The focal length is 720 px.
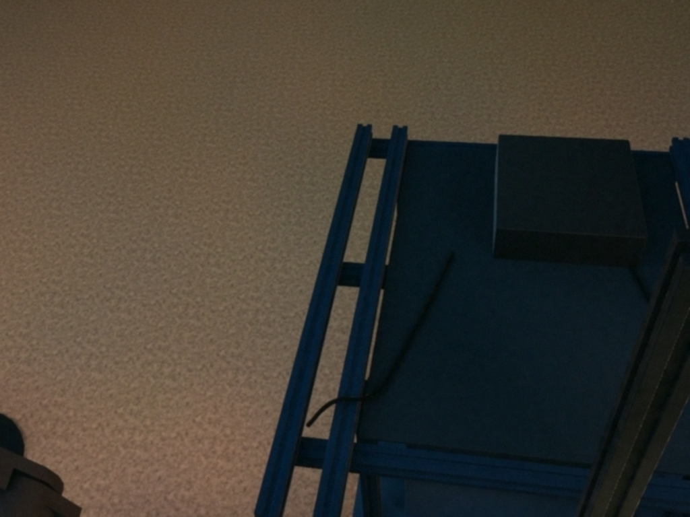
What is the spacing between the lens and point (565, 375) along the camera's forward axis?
3.336 ft

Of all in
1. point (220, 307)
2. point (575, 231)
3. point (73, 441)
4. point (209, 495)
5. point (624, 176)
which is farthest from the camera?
point (220, 307)

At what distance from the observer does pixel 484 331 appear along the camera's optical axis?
1.083 metres

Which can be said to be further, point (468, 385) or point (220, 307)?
point (220, 307)

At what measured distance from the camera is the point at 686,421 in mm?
954

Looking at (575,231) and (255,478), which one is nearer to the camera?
(575,231)

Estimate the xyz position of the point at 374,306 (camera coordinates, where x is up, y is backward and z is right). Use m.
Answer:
(-0.074, -1.100, 0.045)

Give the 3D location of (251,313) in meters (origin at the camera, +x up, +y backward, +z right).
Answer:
(-0.159, -2.086, -0.273)

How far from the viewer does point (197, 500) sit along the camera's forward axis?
5.507ft

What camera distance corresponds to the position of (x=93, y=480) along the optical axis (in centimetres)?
173.2

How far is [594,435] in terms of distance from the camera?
947 millimetres

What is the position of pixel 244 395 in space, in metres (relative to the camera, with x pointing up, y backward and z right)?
(-0.359, -1.882, -0.264)

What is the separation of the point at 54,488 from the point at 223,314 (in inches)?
62.92

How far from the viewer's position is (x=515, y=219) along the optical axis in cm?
115.4

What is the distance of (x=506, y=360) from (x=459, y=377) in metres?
0.075

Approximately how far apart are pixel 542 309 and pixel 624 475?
2.003 feet

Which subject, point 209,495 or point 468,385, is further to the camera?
point 209,495

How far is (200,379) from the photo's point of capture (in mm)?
1928

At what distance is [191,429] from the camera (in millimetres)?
1818

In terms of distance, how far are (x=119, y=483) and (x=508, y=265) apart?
3.634 ft

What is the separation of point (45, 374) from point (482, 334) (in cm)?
137.7

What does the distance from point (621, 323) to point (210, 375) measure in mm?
1177

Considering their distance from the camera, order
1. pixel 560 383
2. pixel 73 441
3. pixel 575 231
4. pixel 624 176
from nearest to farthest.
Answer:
pixel 560 383 → pixel 575 231 → pixel 624 176 → pixel 73 441
